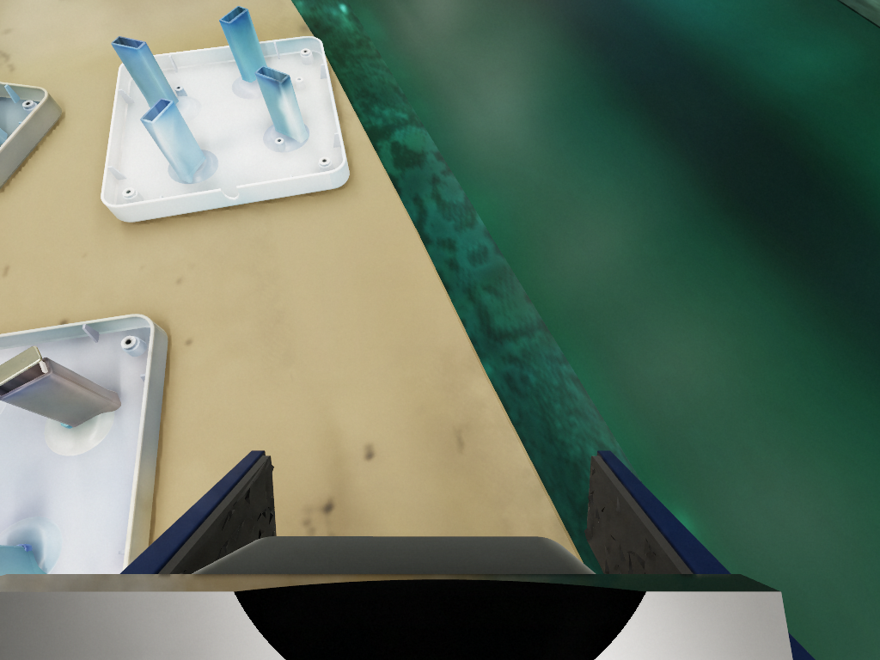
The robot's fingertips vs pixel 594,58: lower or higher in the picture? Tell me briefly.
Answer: In the picture, the robot's fingertips appear lower than pixel 594,58.
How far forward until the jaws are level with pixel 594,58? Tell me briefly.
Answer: Around 27.8cm forward.
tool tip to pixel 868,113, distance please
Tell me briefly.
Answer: About 43.7cm from pixel 868,113.
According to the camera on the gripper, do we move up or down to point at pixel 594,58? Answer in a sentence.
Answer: Shift up, then it points at pixel 594,58.
